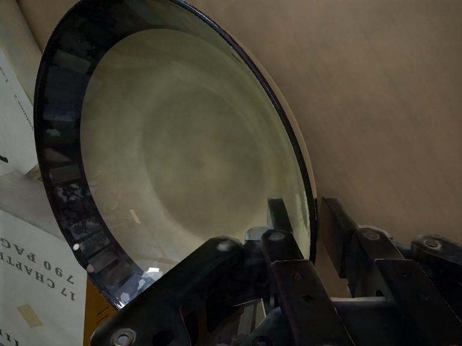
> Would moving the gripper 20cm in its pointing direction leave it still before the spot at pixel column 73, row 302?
No.
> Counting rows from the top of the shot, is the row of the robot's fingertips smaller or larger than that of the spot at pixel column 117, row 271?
Smaller.
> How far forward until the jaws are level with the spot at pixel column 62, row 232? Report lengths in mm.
About 62mm.
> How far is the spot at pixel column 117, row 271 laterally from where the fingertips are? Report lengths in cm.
Left 11.6cm.
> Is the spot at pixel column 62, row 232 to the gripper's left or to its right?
Left.
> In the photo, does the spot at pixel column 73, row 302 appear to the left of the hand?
Yes.
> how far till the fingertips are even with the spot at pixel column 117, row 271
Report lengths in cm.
About 5.4cm.
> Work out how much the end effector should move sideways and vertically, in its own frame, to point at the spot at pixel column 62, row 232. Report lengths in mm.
Left 156mm / down 44mm.
